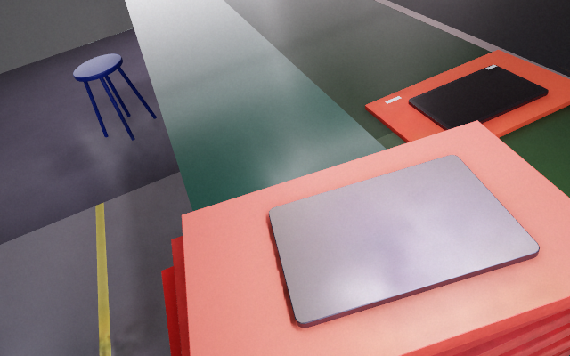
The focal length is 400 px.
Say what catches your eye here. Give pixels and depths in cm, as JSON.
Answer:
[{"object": "tablet", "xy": [362, 254], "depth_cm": 43.4}]

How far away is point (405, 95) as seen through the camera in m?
1.002

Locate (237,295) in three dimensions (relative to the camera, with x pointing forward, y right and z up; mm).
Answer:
(438, -52, -128)

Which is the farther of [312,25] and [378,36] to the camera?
[312,25]

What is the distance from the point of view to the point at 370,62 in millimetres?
1186

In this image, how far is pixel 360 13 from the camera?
4.824 feet

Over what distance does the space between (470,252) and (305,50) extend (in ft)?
3.480

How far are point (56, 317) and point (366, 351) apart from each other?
170.8 cm

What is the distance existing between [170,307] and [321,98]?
72.8 centimetres

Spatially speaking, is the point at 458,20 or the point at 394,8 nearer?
the point at 458,20

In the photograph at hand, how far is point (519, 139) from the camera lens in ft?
2.709

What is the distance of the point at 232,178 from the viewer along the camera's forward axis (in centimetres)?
91.5

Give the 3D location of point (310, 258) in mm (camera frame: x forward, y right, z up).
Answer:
(443, 28, -88)

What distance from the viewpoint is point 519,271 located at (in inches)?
15.47

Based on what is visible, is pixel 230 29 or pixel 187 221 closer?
pixel 187 221

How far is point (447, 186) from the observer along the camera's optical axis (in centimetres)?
48.0

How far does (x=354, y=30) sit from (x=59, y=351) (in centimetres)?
161.2

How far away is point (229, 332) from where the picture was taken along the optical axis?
1.339ft
